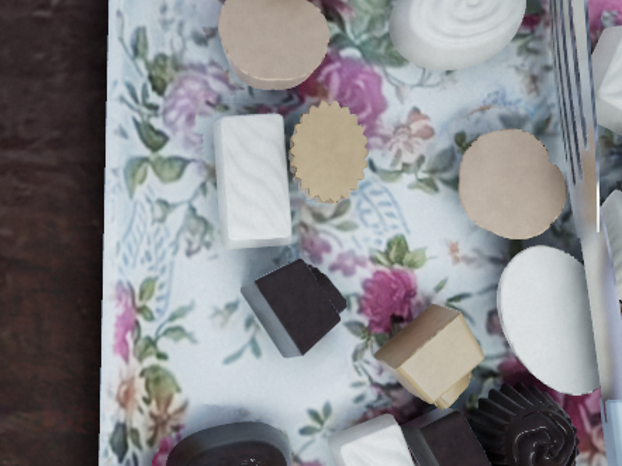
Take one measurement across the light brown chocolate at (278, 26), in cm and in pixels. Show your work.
Real span ≈ 2.7 cm
Endpoints: (233, 71), (305, 0)
Span in the image = sqrt((305 - 233)^2 + (71 - 0)^2) = 101 px
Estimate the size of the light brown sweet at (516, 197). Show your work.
Real span ≈ 3.0 cm
Endpoints: (478, 138), (540, 233)
Span in the image = sqrt((540 - 478)^2 + (233 - 138)^2) = 113 px
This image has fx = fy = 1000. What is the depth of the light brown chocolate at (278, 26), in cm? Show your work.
Depth = focal length * real span / span in the image = 1000 * 2.7 / 101 = 26.7 cm
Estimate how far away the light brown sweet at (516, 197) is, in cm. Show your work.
Depth = focal length * real span / span in the image = 1000 * 3.0 / 113 = 26.5 cm
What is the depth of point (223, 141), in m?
0.259
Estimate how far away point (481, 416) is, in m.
0.264
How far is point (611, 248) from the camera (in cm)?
25.7
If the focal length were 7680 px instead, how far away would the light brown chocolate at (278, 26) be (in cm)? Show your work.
Depth = focal length * real span / span in the image = 7680 * 2.7 / 101 = 205.3 cm
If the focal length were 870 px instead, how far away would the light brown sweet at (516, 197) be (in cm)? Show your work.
Depth = focal length * real span / span in the image = 870 * 3.0 / 113 = 23.1 cm
